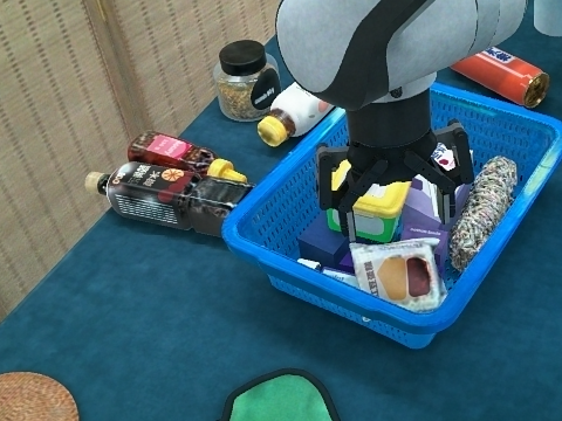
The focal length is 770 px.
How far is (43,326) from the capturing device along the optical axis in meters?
0.87

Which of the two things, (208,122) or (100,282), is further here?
(208,122)

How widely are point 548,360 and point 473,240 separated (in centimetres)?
14.6

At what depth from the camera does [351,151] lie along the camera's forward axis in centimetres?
68.8

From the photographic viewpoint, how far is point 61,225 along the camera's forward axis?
5.439ft

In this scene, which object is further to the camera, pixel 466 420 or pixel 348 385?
pixel 348 385

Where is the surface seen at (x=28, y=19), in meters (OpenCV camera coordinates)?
(-0.460, -0.349, 1.425)

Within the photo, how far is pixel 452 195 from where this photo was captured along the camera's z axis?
728 mm

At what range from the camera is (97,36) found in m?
1.56

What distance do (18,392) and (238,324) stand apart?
0.23 m

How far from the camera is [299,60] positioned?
0.49 m

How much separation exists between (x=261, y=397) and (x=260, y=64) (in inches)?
19.24

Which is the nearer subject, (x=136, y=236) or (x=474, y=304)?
(x=474, y=304)

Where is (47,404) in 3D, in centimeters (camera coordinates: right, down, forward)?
(-23.5, 19.5, 78.7)

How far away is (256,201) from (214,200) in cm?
8.3

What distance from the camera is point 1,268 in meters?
1.56

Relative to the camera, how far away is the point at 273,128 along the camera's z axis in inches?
39.45
